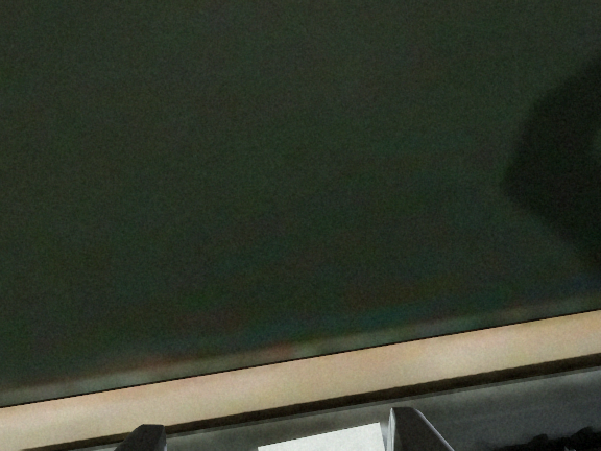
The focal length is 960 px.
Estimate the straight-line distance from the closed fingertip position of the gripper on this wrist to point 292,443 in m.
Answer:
0.061

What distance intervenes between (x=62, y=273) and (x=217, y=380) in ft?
0.114

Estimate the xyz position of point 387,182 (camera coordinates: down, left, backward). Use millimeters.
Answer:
(-8, -16, -178)

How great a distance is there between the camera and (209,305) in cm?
17.8

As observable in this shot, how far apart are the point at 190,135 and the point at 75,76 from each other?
0.92 inches

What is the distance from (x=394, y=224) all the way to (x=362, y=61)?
0.031 m

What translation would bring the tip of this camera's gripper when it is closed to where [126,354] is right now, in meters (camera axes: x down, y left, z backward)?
(-0.004, 0.029, -0.064)

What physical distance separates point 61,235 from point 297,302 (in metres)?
0.045

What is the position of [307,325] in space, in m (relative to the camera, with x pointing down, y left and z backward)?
(0.019, -0.001, -0.179)

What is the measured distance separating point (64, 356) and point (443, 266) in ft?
0.238

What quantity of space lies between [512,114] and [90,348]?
90 millimetres

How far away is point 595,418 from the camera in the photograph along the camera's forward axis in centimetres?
17.5

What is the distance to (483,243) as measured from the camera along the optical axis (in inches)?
7.04

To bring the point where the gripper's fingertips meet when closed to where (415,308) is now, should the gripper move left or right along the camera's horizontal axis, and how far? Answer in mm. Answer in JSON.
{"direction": "right", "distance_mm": 24}

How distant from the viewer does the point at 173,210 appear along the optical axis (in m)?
0.178

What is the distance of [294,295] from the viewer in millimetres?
178

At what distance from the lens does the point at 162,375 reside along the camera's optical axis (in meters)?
0.178

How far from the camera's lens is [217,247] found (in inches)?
7.00

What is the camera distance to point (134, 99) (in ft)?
0.580

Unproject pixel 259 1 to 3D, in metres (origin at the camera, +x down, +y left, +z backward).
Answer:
(-0.041, 0.008, -0.177)

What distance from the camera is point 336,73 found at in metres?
0.178
